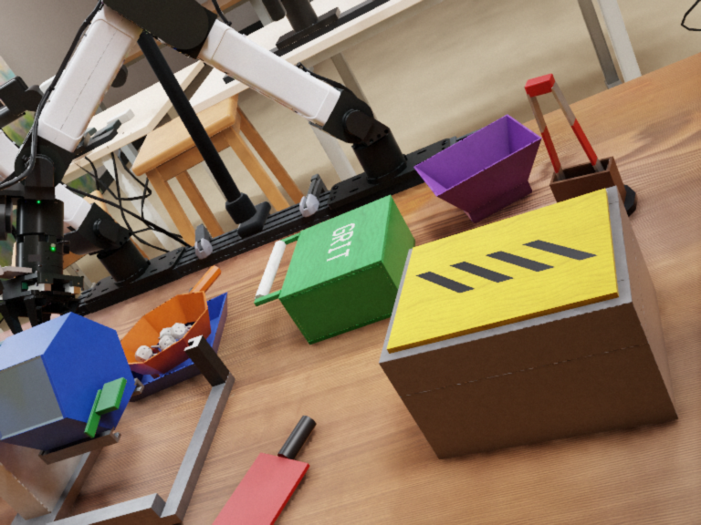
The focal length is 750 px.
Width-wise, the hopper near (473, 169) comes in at five inches.
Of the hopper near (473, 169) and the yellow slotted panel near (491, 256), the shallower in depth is the yellow slotted panel.
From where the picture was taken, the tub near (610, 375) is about twenty-one inches away.
